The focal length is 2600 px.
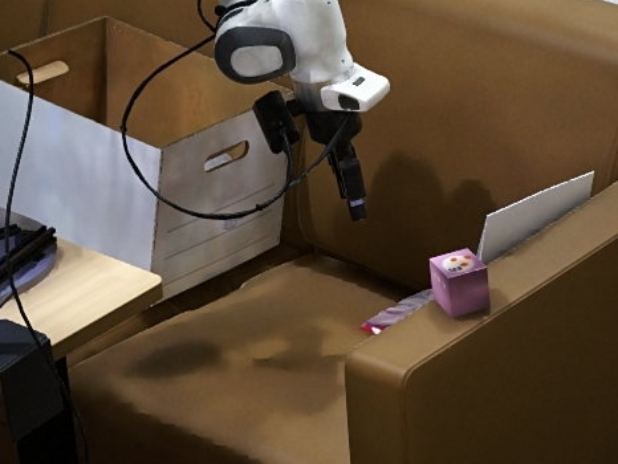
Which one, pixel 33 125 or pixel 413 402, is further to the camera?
pixel 33 125

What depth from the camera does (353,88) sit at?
11.461 ft

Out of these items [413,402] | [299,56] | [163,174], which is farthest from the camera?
[163,174]

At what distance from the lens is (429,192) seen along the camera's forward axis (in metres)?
3.77

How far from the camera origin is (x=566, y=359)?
3409mm

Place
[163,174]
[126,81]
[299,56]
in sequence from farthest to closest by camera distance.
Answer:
[126,81], [163,174], [299,56]

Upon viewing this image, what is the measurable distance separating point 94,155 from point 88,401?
368mm

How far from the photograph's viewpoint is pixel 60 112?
3.80 meters

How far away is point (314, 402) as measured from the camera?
11.568ft

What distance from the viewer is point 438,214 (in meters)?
3.76

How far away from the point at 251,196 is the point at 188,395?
17.31 inches

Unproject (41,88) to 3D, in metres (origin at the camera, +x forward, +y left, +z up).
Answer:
(4.056, 0.418, 0.225)

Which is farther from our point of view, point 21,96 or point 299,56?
point 21,96

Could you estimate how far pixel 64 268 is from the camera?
3362mm

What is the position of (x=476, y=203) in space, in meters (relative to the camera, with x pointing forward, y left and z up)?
(3.716, -0.240, 0.041)

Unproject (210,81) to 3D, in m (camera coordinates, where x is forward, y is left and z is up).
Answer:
(4.018, 0.153, 0.233)

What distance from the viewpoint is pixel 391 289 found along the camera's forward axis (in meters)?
3.90

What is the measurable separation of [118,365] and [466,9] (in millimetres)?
715

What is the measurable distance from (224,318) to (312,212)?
0.955 feet

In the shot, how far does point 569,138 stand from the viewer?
11.859 feet

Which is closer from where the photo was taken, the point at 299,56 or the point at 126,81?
the point at 299,56

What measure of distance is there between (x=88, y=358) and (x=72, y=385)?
0.260 feet

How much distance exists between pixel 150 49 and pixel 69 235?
14.90 inches
